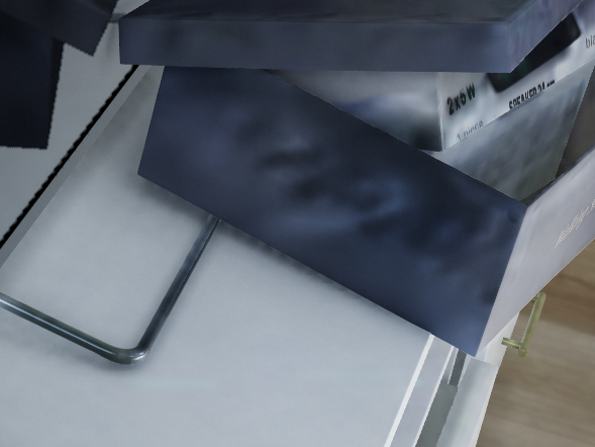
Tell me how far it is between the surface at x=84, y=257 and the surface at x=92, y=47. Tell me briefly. Somewhere around 0.14 meters.
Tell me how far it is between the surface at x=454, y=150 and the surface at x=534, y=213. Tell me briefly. Somewhere around 0.08 meters.
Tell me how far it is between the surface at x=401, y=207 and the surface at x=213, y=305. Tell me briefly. Somewhere around 0.14 meters.
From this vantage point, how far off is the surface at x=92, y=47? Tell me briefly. 1.61 meters from the camera.
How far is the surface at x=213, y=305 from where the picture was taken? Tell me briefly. Somewhere near 1.61 meters.
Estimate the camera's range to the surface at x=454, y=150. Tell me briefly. 1.64 meters or so.
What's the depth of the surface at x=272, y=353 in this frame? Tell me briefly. Around 1.57 meters.
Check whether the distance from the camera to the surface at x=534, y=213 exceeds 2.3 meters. no
